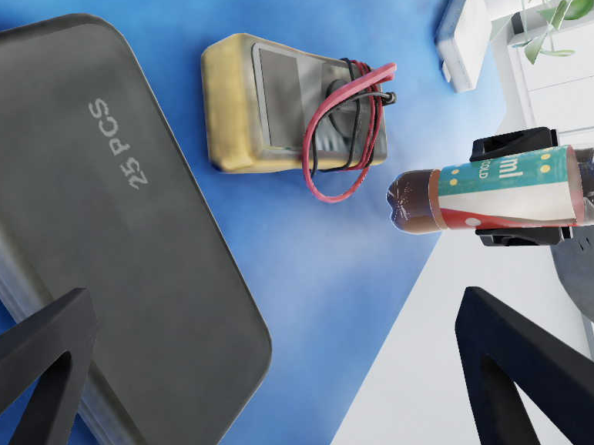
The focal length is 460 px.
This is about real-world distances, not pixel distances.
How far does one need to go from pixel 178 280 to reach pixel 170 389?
4.9 centimetres

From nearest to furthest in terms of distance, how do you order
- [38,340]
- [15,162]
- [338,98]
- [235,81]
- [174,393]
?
[38,340] < [15,162] < [174,393] < [235,81] < [338,98]

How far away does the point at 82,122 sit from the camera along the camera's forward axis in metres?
0.186

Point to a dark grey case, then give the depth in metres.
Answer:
[37, 181], 0.170 metres

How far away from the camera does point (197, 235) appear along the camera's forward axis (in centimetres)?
23.0

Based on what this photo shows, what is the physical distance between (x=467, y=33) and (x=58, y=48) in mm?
607

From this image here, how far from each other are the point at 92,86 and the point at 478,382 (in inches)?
7.00

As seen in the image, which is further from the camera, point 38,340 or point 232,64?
point 232,64

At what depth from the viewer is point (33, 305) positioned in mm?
170

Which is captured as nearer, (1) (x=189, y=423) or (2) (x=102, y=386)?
(2) (x=102, y=386)

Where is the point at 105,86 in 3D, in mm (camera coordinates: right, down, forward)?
(-84, -60, 195)

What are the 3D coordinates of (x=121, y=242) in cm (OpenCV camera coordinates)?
(-7.6, 0.8, 19.7)

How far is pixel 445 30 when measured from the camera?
624 millimetres

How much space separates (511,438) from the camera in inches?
3.79

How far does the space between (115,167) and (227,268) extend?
0.080 metres

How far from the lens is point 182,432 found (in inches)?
8.49

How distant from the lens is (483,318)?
0.102 meters

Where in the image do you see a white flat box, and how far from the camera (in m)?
(468, 39), 0.653 m

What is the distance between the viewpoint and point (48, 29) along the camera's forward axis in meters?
0.177
